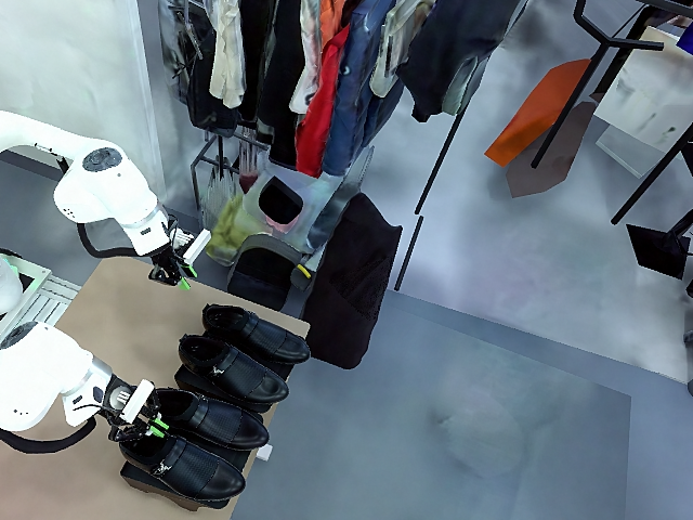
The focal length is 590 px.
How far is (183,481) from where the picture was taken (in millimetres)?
1184

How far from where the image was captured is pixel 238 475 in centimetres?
119.3

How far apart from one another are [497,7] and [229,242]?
4.768 feet

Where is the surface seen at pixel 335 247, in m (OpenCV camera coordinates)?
(-0.042, -0.046, 2.194)

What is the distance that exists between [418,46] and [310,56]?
1.055ft

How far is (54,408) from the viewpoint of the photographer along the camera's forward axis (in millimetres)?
1379

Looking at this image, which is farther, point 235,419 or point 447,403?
point 447,403

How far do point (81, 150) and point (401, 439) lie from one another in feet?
5.57

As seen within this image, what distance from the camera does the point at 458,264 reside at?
2.90 meters

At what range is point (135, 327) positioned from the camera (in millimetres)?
1521

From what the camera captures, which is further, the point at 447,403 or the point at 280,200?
the point at 447,403

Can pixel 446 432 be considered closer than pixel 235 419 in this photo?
No

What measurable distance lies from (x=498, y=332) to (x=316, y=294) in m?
1.03

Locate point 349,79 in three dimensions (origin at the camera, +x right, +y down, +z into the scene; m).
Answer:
(0.008, -0.529, 1.740)

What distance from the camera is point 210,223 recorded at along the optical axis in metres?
2.63

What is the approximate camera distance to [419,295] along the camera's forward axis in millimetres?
2771

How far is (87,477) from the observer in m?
1.31
